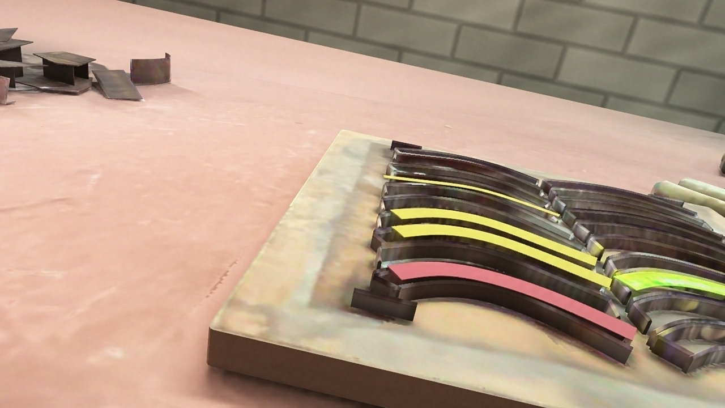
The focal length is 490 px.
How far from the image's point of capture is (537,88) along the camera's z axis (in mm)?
1122

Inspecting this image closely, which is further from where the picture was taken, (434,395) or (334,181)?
(334,181)

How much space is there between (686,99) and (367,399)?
3.942ft

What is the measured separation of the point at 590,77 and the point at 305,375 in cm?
114.3

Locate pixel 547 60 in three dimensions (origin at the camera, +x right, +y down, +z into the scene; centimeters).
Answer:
(41.8, -32.5, 109.7)

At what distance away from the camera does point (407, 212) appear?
0.205 m

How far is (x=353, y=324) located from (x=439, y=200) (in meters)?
0.106

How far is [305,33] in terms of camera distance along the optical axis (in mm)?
1201

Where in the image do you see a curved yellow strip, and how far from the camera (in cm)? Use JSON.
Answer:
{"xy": [494, 224], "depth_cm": 21.1}

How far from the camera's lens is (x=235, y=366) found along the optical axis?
0.434ft

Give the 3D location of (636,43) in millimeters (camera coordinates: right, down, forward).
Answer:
(591, -345, 1046)

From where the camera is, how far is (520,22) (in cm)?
108.3

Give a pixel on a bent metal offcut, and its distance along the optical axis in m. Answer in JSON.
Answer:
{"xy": [142, 76], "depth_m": 0.399}

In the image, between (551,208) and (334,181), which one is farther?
(551,208)

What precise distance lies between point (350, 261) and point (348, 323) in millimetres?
35

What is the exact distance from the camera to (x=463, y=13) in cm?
110.3

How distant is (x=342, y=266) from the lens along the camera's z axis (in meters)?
0.170

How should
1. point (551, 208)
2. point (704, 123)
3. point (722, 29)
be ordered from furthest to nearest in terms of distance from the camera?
point (704, 123), point (722, 29), point (551, 208)

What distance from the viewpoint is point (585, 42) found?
106.8cm

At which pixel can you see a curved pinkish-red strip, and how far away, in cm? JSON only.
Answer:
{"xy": [579, 310], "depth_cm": 15.8}
